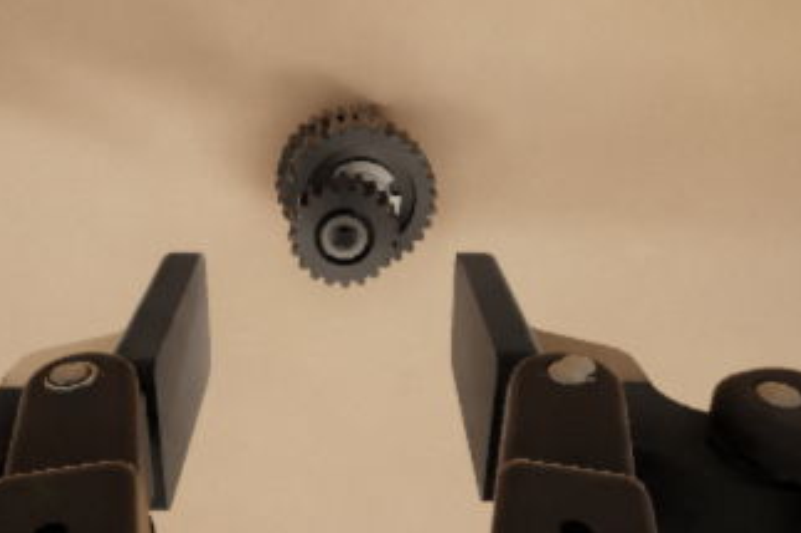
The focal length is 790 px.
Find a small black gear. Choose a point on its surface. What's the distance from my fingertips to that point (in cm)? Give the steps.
Where the fingertips would meet: pixel (331, 301), depth ≈ 13.3 cm
Small black gear: pixel (375, 234), depth ≈ 15.8 cm
Forward = object depth − fingertip depth = 15.8 − 13.3 = 2.5 cm
Right of the fingertips ≈ 0.8 cm
Down from the fingertips ≈ -1.1 cm
Distance = √(forward² + right² + down²) = √(2.5² + 0.8² + (-1.1)²) = 2.8 cm
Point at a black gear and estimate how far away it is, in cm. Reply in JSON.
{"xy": [405, 159], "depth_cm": 16.3}
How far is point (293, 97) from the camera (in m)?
0.181
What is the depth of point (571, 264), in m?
0.195
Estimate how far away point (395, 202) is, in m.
0.166
